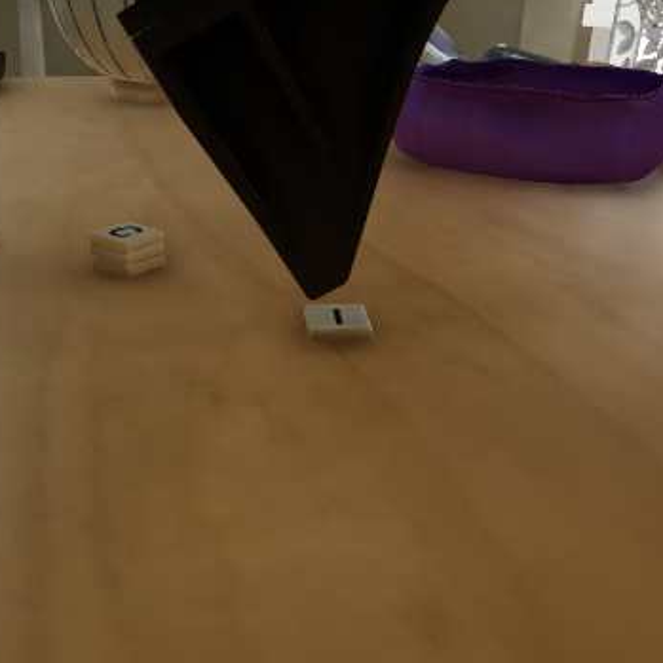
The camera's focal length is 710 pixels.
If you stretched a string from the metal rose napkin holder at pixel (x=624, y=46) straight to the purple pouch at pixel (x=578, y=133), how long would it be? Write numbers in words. Three hundred ninety millimetres
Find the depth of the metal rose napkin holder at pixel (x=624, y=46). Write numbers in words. Six hundred ninety-five millimetres
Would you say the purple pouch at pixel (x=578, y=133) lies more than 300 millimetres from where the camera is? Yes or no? Yes
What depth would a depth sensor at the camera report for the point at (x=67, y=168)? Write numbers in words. Three hundred ninety-two millimetres
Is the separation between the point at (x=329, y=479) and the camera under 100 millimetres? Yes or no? No
